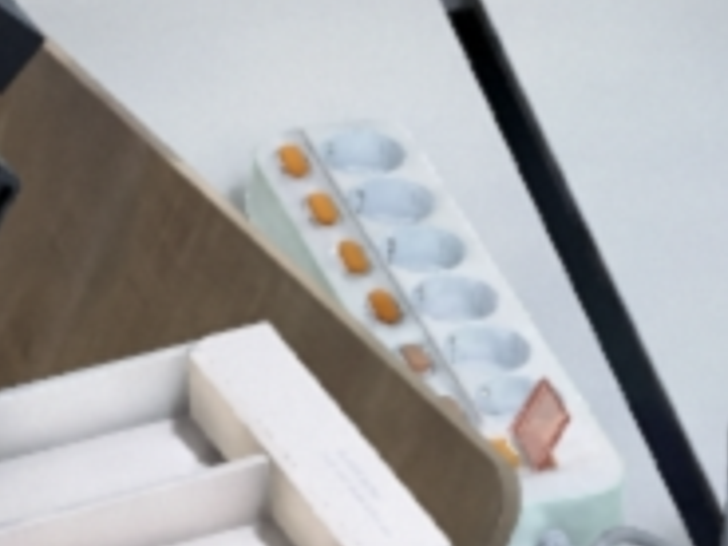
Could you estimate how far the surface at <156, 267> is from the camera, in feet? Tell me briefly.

In this image, the depth of the surface at <156, 267> is roughly 9.7 feet.

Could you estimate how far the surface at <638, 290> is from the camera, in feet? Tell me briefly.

In this image, the depth of the surface at <638, 290> is roughly 11.1 feet.

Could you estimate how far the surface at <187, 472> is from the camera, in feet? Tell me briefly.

In this image, the depth of the surface at <187, 472> is roughly 8.8 feet.

